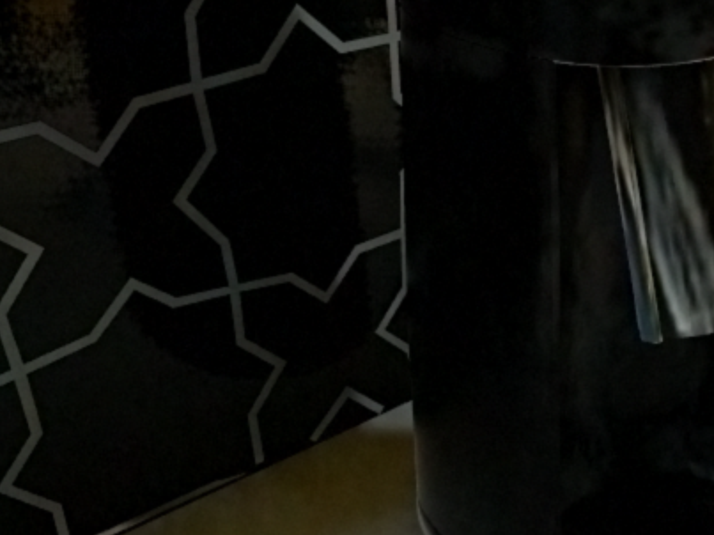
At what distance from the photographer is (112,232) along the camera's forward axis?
57.5cm

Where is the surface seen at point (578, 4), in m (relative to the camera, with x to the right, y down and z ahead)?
(0.074, -0.088, 0.409)

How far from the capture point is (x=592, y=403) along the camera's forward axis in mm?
563

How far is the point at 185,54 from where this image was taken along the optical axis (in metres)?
0.567

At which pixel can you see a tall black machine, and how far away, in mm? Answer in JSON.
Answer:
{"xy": [619, 247], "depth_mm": 534}

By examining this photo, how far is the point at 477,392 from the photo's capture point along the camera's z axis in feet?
1.675

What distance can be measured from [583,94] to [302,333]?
0.228m

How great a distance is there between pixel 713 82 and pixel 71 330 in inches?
12.08

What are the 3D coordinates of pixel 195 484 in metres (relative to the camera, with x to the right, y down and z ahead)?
(-0.083, 0.113, 0.650)

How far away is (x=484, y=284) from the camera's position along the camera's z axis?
0.482 metres

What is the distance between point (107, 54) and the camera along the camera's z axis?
547 millimetres

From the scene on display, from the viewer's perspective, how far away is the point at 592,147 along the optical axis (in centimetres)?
50.8

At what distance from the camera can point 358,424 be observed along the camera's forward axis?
2.310 ft

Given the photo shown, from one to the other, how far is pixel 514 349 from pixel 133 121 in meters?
0.201
